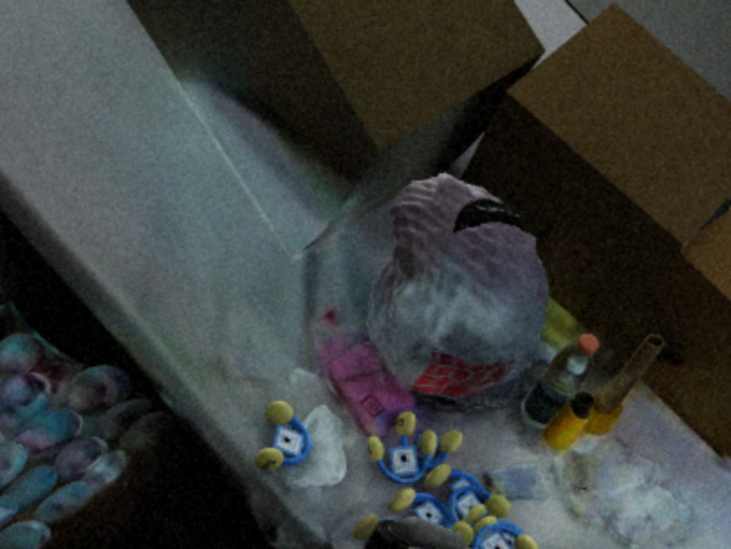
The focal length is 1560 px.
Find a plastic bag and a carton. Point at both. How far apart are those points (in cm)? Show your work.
Plastic bag: pixel (448, 293), depth ≈ 237.5 cm
Carton: pixel (609, 172), depth ≈ 257.6 cm
Offset across the image ≈ 33.6 cm
Depth offset = 257.6 - 237.5 = 20.1 cm
Distance = √(offset across the image² + depth offset²) = √(33.6² + 20.1²) = 39.2 cm
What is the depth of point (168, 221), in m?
2.572
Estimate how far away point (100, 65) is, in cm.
268.6
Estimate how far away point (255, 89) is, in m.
2.663
